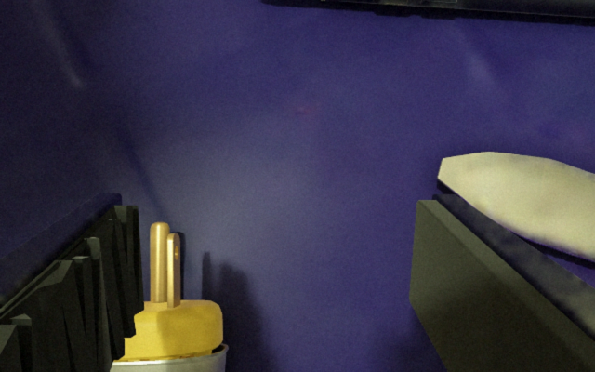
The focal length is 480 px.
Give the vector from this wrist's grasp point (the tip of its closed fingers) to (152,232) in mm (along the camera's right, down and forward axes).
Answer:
(-33, 0, 38)

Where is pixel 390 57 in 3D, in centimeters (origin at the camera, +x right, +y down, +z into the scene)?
(2.8, -3.9, 14.4)

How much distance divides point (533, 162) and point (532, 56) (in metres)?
0.04

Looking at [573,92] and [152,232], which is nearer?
[152,232]

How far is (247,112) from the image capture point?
140 mm

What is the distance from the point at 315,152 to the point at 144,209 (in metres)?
0.05

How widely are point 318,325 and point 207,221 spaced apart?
41 millimetres

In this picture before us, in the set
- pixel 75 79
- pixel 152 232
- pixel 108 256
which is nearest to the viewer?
pixel 108 256

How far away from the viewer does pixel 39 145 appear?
0.448 feet

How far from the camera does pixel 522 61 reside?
0.474 ft

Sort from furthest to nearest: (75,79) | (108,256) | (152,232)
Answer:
(75,79)
(152,232)
(108,256)

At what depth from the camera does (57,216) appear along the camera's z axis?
13.2cm

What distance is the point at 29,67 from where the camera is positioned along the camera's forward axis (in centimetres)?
14.2

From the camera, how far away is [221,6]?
0.15 metres

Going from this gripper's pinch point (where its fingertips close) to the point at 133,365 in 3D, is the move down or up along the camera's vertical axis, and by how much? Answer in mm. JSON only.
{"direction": "down", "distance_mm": 26}

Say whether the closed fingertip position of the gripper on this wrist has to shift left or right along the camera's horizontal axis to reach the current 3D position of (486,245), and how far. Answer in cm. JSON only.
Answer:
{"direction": "right", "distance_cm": 2.7}

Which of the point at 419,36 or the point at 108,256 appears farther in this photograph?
the point at 419,36

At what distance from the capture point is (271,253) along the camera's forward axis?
131 mm

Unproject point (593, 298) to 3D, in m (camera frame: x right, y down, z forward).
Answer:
(0.029, 0.011, 0.046)

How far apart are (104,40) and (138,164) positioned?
40mm

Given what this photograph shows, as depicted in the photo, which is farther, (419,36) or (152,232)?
(419,36)

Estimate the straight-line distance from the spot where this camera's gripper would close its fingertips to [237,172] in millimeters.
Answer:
57

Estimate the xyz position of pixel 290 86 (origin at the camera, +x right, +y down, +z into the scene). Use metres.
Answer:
(-0.002, -0.029, 0.142)

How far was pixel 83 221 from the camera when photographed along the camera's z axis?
0.214 feet

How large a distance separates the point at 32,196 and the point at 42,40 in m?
0.05

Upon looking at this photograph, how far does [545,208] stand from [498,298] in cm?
8.8

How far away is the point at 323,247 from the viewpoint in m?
0.13
